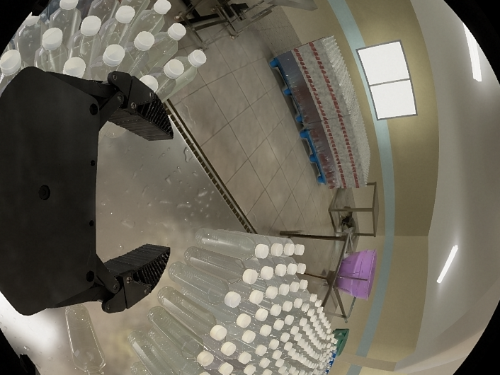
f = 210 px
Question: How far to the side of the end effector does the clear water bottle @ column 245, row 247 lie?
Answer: Right 5.2 centimeters

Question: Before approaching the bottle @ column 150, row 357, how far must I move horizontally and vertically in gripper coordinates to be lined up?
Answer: Left 12.6 centimeters, then down 34.5 centimeters

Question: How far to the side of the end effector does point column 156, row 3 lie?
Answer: Left 7.3 centimeters

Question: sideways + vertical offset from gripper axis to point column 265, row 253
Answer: Right 9.6 centimeters, then down 12.7 centimeters

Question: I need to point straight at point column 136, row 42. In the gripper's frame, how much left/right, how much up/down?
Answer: Left 8.4 centimeters, then up 22.0 centimeters

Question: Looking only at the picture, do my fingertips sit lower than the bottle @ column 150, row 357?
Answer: No

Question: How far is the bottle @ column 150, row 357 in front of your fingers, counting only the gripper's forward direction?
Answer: 10.3 centimeters

